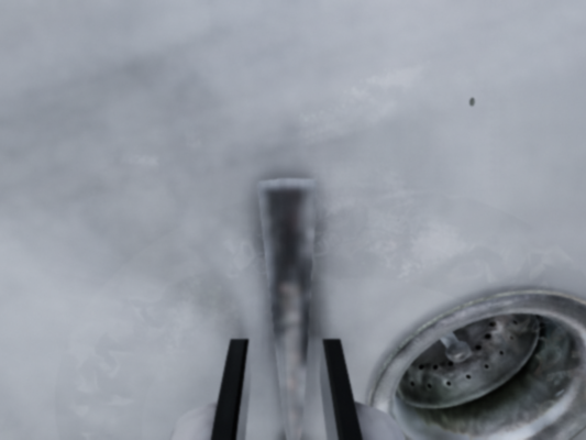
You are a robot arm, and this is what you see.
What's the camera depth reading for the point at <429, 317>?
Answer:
139 mm
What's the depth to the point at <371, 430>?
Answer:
92 mm
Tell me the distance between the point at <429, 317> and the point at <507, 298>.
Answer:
30 mm
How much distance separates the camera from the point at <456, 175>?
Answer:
111 mm
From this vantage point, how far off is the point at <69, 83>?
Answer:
77 mm
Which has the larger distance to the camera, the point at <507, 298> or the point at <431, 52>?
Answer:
The point at <507, 298>
